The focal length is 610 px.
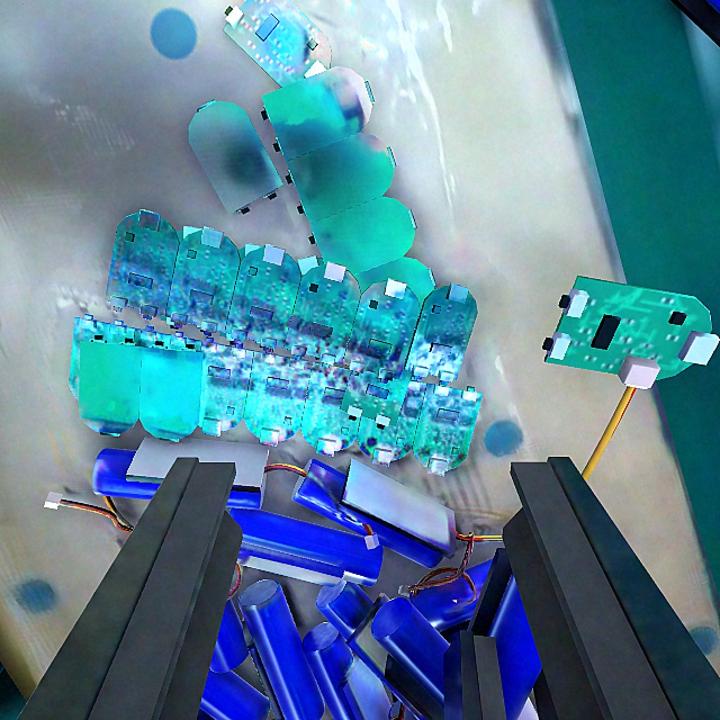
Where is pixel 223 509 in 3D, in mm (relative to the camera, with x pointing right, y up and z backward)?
(-25, -27, -111)

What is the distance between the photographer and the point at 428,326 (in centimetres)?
24.3

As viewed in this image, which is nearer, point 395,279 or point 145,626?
point 145,626

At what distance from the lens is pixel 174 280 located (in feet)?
0.779

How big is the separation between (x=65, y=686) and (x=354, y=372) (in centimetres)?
17.6

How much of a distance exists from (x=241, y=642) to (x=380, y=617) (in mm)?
69

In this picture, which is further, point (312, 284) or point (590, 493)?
point (312, 284)

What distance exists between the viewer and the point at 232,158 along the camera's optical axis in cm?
22.9

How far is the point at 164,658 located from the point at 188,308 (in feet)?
0.578

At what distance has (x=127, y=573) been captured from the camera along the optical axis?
3.65 inches

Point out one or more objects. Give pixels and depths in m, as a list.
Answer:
- turquoise circuit board (324, 128): 0.225 m
- green circuit board (602, 312): 0.148 m

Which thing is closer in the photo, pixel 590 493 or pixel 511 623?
pixel 590 493

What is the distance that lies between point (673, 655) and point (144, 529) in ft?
0.265

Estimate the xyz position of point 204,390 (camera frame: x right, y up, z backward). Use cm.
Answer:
(-6.5, -1.3, -25.3)

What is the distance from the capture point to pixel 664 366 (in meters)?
0.156

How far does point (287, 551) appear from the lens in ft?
0.824

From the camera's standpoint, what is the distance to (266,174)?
23.1 cm

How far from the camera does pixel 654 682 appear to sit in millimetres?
77
